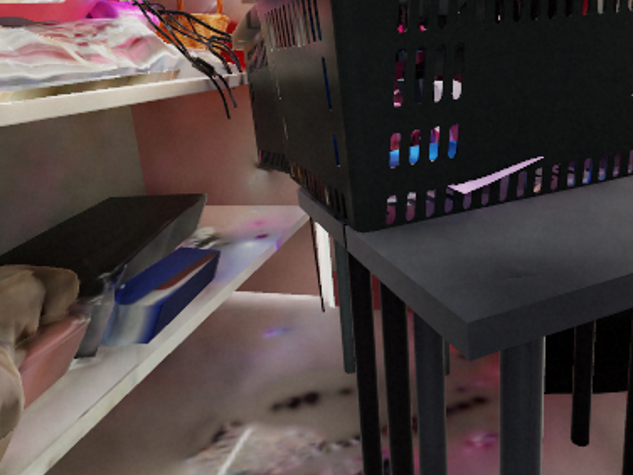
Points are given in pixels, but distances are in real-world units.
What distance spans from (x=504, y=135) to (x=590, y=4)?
0.115 m

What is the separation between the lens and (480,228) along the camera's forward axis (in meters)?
0.347

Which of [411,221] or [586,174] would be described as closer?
[411,221]

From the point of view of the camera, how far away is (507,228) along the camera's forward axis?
34.0 centimetres

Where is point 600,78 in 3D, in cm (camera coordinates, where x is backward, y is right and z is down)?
(-37.2, 22.7, -12.6)

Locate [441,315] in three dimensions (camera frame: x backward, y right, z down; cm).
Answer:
(-25.9, 6.7, 3.8)

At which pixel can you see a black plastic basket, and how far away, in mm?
(512, 118), 366 mm

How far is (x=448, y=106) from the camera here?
0.349 metres

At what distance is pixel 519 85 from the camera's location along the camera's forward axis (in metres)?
0.357

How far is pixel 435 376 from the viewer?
39.6cm

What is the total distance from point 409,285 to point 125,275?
48.5cm

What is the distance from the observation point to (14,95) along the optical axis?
1.439 ft

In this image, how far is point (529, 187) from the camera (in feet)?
1.288

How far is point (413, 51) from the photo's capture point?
1.076 feet

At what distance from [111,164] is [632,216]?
41.08 inches

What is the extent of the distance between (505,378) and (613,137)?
0.243 meters

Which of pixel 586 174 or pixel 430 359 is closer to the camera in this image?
pixel 430 359

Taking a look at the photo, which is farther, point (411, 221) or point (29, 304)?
point (29, 304)
